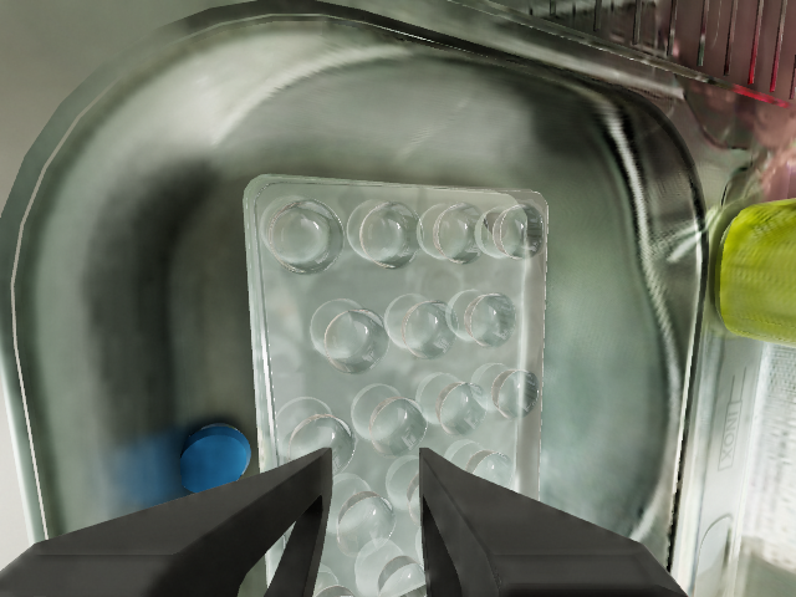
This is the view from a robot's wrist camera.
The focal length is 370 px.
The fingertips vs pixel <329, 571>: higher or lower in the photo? Higher
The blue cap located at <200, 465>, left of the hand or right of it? Left
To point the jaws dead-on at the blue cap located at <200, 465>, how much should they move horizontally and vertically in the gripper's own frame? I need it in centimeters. 11.8 centimeters to the left / 6.9 centimeters down
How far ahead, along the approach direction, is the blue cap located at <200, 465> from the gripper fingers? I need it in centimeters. Approximately 11.2 centimeters
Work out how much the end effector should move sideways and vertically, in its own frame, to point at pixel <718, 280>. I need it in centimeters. 21.0 centimeters to the right / 4.7 centimeters up
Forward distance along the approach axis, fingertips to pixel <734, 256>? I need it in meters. Approximately 0.119 meters
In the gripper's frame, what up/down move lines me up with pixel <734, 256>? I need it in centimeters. 6.2 centimeters up
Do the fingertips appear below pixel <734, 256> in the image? Yes
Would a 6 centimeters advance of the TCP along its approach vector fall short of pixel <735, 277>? Yes
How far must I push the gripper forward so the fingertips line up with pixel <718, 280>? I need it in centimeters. Approximately 12.8 centimeters
